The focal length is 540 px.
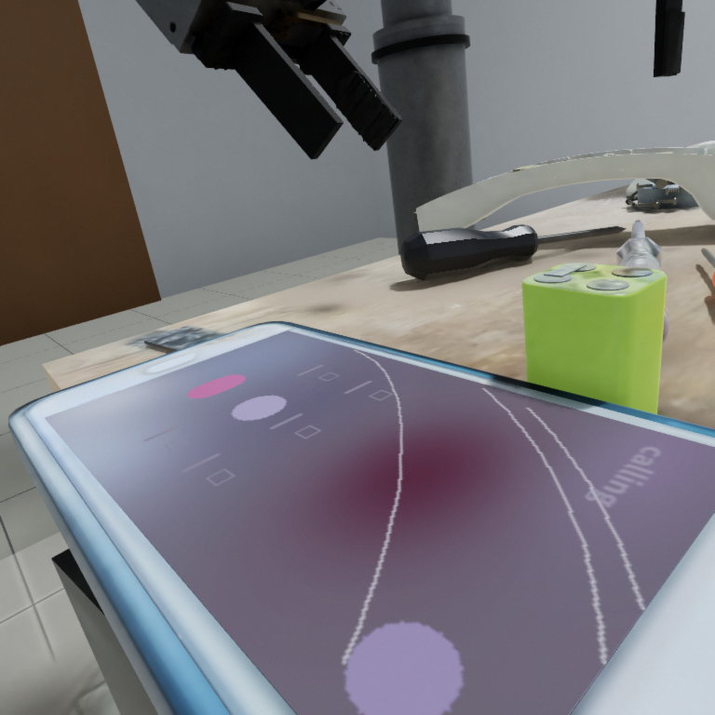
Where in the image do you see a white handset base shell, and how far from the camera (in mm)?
[674,167], 255 mm

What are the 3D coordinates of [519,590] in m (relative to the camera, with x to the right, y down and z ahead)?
(0.019, 0.027, 0.063)

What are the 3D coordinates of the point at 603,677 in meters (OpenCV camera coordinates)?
(0.024, 0.031, 0.052)

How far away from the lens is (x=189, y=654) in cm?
6.1

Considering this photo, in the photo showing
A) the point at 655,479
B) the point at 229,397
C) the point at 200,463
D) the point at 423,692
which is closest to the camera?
the point at 423,692

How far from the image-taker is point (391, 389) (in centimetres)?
11.9

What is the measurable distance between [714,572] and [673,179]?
252 millimetres

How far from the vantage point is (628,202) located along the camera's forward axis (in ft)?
1.21

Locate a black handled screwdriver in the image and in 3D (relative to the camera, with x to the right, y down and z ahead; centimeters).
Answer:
[467,251], at (5.1, -4.9, 24.8)

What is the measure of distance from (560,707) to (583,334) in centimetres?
6.9

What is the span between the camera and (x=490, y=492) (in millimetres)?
80

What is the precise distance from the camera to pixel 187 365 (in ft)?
0.51

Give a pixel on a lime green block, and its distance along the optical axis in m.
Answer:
(586, 306), 0.100 m

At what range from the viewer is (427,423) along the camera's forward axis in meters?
0.10

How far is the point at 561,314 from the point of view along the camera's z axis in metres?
0.10

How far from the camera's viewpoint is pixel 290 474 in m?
0.09

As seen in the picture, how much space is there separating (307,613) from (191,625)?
0.01m

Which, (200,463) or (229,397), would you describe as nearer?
(200,463)

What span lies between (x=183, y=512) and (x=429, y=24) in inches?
31.74

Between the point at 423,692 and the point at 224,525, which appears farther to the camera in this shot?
the point at 224,525
